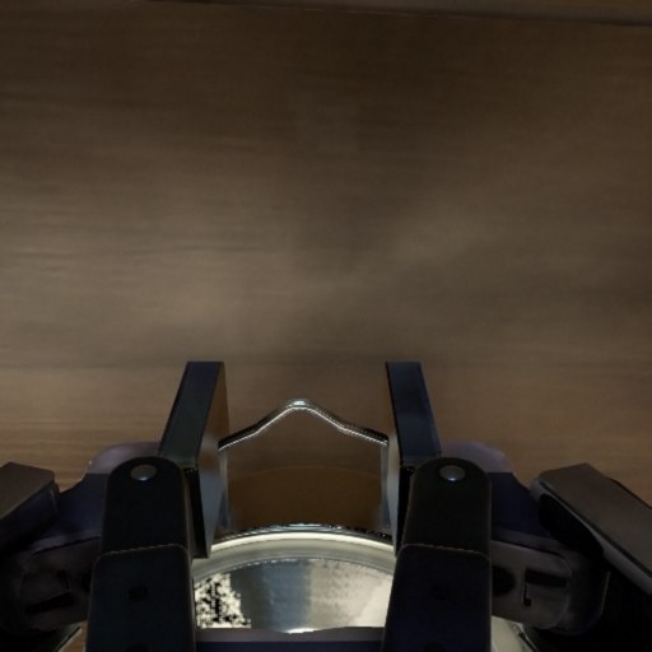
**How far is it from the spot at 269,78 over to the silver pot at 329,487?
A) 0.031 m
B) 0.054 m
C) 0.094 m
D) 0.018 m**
C)

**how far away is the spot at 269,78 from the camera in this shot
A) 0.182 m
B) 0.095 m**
A)

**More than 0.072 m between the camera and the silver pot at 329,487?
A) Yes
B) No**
A)

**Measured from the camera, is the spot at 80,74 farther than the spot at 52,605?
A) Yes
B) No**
A)

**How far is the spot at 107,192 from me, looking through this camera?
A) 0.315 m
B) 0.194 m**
B)

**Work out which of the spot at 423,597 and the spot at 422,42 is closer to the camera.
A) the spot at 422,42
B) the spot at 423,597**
B)

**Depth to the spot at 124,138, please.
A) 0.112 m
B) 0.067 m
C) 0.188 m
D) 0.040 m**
C)

